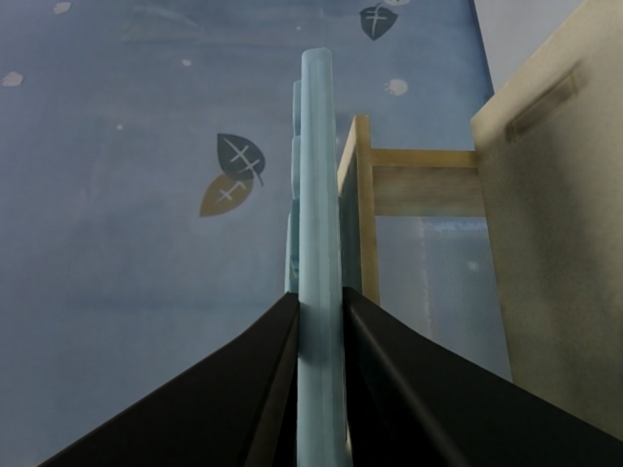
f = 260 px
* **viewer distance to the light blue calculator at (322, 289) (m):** 0.05
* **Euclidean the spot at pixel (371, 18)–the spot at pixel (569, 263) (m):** 0.37
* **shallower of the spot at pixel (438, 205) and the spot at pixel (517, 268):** spot at pixel (517, 268)
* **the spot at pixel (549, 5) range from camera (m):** 0.21
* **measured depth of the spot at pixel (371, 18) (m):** 0.33
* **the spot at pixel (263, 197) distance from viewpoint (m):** 0.24
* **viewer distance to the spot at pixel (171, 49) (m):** 0.31
